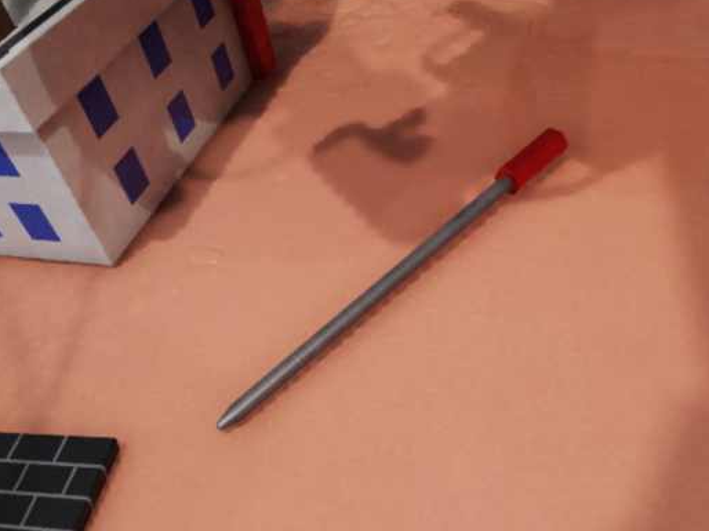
From the camera, how far is the rod seen at 544,145?
[1] 113 millimeters
[2] 220 millimeters
[3] 30 millimeters
[4] 58 millimeters
[2]
From the camera, how far is point 50,6?
[1] 201 millimeters
[2] 132 millimeters
[3] 307 millimeters
[1]
From the camera, how far is point 231,35?
[1] 288 millimeters
[2] 452 millimeters
[1]
From the camera, how far is point 123,339?
[1] 202 millimeters
[2] 372 millimeters
[1]
From the camera, how far is point 701,374?
[1] 242 millimeters
[2] 106 millimeters
[3] 367 millimeters
[4] 160 millimeters
[4]
From the camera, how far is point 431,458?
[1] 77 millimeters
[2] 54 millimeters
[3] 155 millimeters
[4] 109 millimeters
[3]
